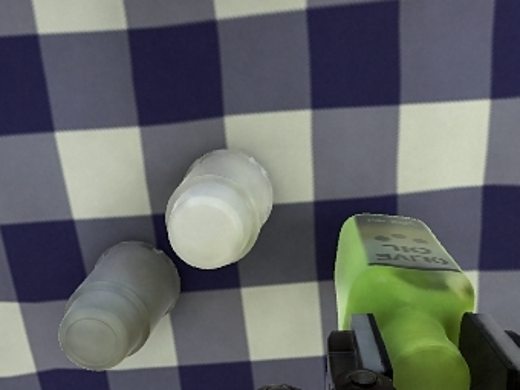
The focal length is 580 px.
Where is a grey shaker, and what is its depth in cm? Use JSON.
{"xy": [118, 288], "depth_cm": 25.1}
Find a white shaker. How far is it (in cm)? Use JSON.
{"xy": [233, 222], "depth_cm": 21.9}
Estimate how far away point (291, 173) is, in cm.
28.2
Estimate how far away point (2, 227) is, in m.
0.297
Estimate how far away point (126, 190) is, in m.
0.288
